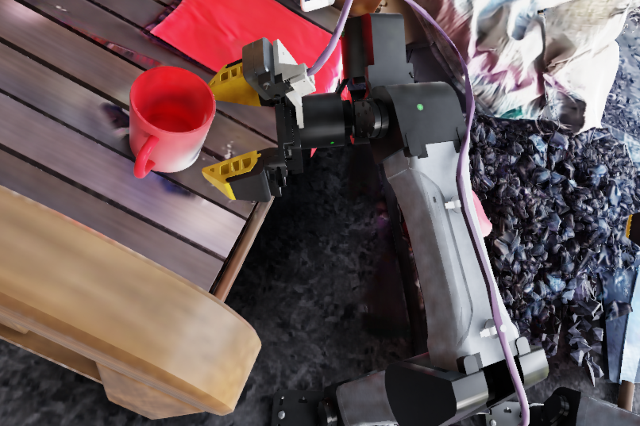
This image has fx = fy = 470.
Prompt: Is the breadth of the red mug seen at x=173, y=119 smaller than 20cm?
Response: Yes

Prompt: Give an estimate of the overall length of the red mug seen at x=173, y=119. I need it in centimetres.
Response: 11.3cm

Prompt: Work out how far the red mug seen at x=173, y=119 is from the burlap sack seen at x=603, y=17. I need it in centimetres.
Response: 86.3cm

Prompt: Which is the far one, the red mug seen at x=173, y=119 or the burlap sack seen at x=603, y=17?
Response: The burlap sack

